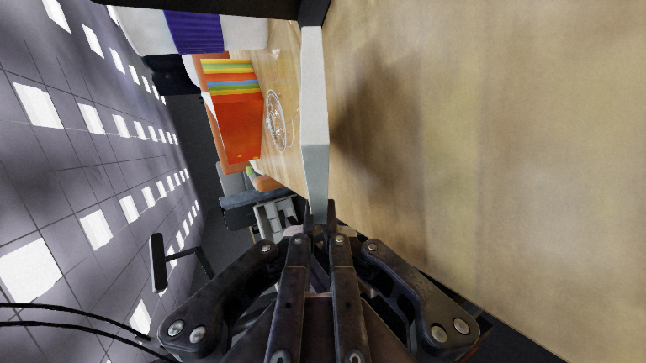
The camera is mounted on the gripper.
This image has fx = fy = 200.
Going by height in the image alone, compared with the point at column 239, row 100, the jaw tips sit lower.
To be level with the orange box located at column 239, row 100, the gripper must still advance 28.1 cm.
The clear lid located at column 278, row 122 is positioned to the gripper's left.
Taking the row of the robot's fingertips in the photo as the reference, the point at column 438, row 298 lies below it.
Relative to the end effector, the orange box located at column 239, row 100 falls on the left.
